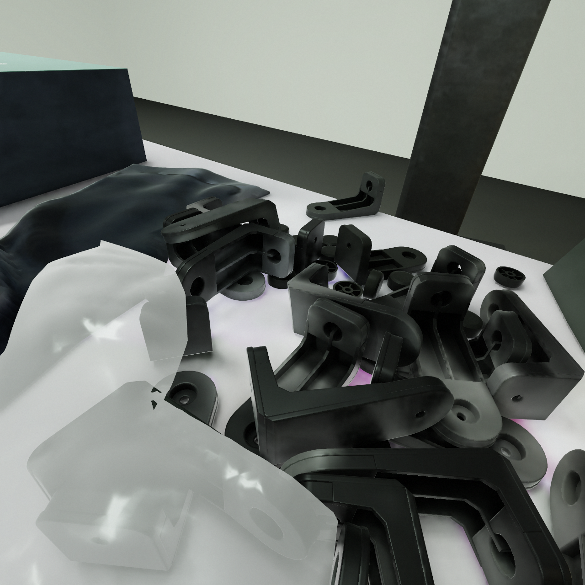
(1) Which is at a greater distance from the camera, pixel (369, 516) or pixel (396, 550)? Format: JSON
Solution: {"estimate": "pixel (369, 516)"}
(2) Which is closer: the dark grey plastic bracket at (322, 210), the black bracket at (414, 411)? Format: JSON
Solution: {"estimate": "black bracket"}
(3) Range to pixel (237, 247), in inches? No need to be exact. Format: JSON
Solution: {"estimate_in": 10}
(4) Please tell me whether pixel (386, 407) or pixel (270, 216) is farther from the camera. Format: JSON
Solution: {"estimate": "pixel (270, 216)"}
